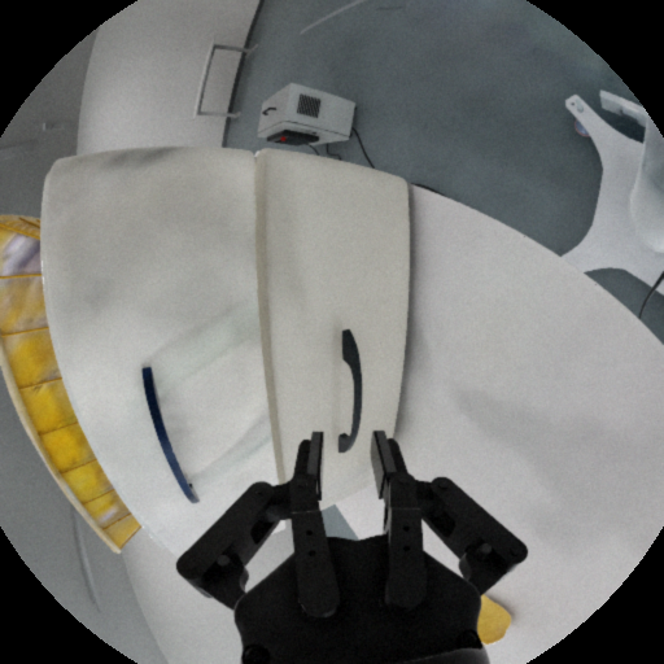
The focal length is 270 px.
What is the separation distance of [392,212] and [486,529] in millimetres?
245

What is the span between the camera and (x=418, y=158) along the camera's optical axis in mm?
973

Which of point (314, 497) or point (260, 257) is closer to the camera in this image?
point (314, 497)

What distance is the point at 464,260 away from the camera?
0.678 ft

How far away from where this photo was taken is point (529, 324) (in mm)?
166

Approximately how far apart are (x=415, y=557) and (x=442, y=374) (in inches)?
8.03

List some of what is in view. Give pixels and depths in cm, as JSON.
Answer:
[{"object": "control box", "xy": [305, 112], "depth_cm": 105.3}]

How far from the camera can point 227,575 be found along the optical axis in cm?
6.3

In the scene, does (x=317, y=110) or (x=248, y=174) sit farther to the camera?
(x=317, y=110)

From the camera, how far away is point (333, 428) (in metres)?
0.250

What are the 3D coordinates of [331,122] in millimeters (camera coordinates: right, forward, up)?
(-4, 1153, 1164)

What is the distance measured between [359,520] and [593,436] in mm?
455

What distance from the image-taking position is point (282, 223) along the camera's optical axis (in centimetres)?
17.3

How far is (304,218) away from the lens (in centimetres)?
18.1

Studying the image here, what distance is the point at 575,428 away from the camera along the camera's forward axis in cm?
13.5

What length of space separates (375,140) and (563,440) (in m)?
1.493

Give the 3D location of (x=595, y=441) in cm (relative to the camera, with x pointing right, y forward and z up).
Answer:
(20.2, 11.8, -8.4)

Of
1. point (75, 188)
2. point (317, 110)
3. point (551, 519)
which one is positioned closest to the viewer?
point (75, 188)
